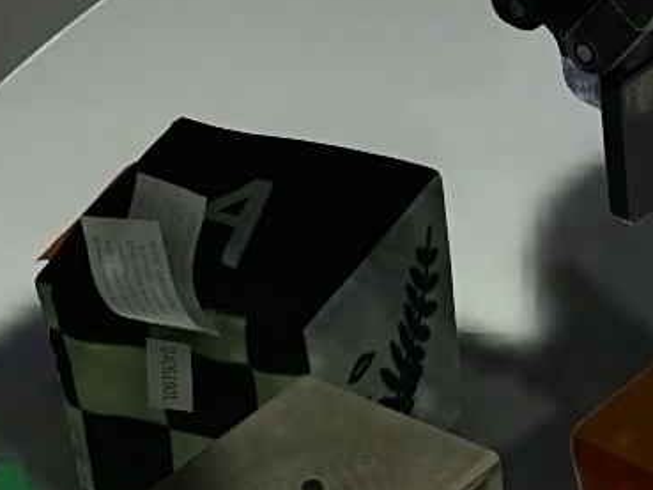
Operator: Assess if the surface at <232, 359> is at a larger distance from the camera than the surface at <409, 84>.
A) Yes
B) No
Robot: B
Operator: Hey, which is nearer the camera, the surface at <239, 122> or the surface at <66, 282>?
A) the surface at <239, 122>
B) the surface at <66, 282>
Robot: B
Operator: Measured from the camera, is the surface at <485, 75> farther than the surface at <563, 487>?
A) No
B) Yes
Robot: B
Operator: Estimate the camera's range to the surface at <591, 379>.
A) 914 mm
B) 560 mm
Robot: A
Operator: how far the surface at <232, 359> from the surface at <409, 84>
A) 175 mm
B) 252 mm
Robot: B
